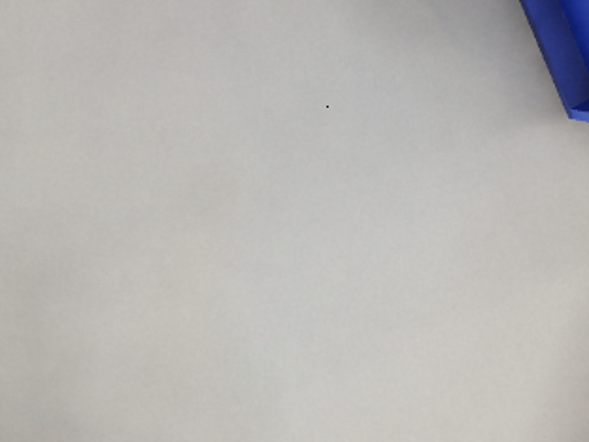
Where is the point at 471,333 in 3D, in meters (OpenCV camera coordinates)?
(0.045, 0.029, 0.313)

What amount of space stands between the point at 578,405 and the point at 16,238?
15.5 cm

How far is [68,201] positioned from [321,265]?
65mm

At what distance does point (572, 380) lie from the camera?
0.325 metres

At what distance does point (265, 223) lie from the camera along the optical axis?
0.292 metres

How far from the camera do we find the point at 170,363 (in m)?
0.291

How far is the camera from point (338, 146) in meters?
0.294

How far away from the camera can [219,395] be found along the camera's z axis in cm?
29.6

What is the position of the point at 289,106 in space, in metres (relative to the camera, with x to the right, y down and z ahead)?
(-0.001, -0.027, 0.288)

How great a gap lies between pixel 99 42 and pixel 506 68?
102 mm

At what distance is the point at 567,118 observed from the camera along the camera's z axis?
12.22 inches

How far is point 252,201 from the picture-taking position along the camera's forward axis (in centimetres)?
29.0

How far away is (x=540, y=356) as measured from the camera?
1.052 feet

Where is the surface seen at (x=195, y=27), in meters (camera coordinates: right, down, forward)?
(-0.023, -0.045, 0.278)

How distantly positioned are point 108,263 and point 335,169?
0.060 m

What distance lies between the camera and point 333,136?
0.293m

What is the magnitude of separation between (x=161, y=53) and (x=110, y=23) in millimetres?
14

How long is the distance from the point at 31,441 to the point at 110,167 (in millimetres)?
68
